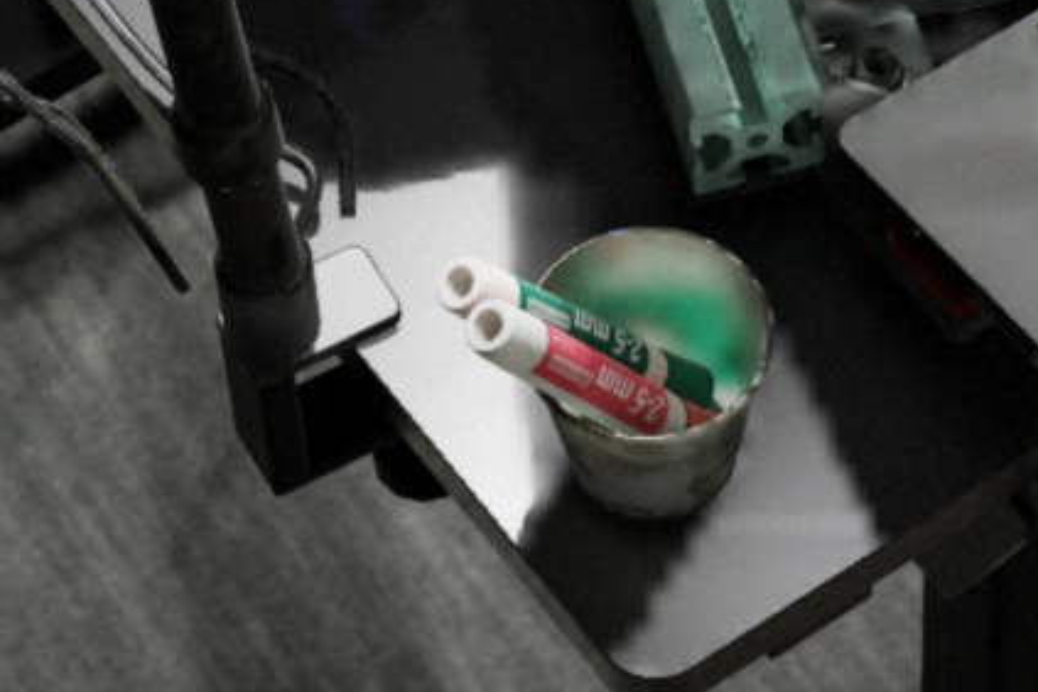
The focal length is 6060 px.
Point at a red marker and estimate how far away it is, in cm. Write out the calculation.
Location: (580, 388)
Opposite edges: (559, 402), (589, 348)
Apparent size = √((589 - 559)² + (402 - 348)²) = 62 px
True size ≈ 1.7 cm
Depth = focal length · true size / apparent size = 6060 · 1.7 / 62 = 166.2 cm
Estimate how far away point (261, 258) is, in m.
1.686
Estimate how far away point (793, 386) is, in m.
1.730
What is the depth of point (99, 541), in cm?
285.7
